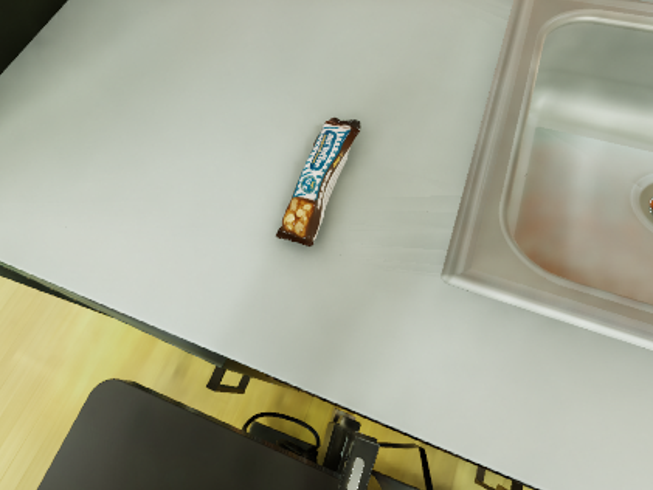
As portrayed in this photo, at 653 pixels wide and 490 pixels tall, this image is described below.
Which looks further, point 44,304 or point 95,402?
point 44,304

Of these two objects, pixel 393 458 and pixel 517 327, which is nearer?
pixel 517 327

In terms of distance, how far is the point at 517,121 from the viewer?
1.150ft

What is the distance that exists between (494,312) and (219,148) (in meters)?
0.277

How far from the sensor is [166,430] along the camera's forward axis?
272 millimetres

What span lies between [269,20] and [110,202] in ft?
0.889

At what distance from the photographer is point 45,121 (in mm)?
367

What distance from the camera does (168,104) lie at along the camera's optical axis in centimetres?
37.2

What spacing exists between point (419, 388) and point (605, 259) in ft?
0.952

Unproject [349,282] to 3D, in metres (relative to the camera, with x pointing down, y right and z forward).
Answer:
(0.030, 0.018, 0.294)

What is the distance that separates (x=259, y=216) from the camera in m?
0.318

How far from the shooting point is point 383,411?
25.7 centimetres

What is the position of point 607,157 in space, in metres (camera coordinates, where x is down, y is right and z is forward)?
(-0.105, 0.333, 0.468)

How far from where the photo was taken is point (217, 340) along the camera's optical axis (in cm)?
27.7

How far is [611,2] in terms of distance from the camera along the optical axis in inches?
16.08

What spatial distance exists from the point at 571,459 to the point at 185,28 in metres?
0.532

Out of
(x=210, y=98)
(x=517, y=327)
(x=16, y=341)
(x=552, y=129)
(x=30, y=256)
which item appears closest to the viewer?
(x=517, y=327)
